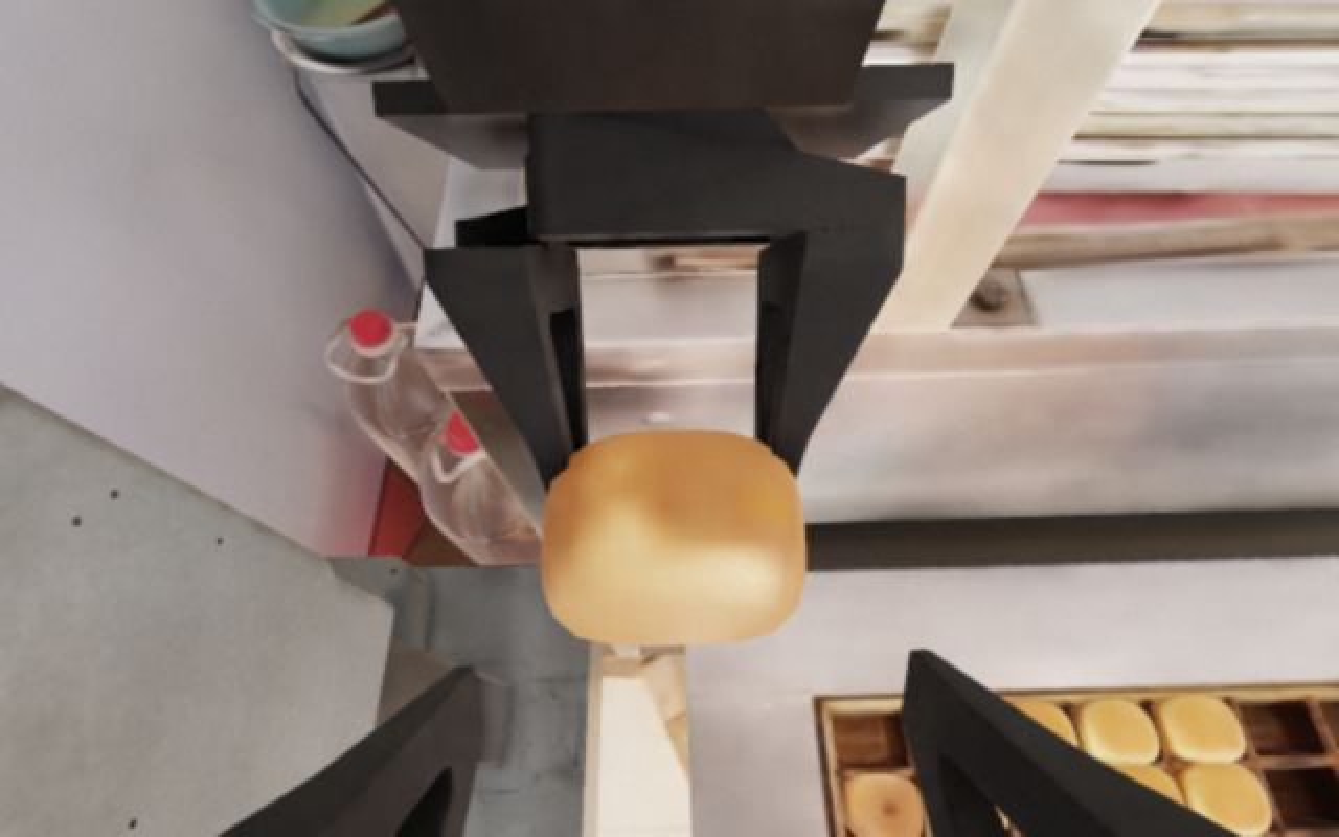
width across the golden loaf @ [727, 538] (centimeters) ... 5.5
greater camera distance (the off-white slab @ [1241, 130], the golden loaf @ [727, 538]) ... off-white slab
